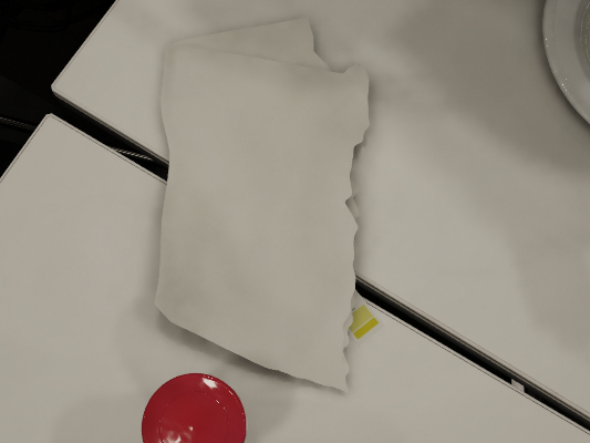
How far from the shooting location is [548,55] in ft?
1.770

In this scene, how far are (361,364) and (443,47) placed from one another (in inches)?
9.24

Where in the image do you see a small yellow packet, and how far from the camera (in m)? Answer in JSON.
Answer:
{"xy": [369, 319], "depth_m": 0.497}

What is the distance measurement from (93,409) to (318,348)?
5.74 inches

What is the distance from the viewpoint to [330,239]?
0.492m

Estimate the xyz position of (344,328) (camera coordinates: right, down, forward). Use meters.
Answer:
(0.032, 0.069, 0.490)

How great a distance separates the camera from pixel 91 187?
0.510m

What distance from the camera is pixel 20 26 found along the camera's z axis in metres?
0.753

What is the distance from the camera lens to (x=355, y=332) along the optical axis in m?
0.495

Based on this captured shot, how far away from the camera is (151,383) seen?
48.1 cm

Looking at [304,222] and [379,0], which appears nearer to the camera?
[304,222]

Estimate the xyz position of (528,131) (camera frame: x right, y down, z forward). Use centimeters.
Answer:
(16.4, -6.3, 53.7)

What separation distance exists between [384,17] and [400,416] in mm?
281

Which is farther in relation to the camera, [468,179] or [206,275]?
[468,179]

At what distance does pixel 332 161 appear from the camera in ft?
1.656

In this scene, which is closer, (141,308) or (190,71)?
(141,308)

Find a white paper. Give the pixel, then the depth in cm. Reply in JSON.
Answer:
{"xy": [287, 281], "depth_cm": 49.2}

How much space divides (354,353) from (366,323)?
0.068 ft

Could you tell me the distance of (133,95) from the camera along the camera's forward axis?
1.732 feet
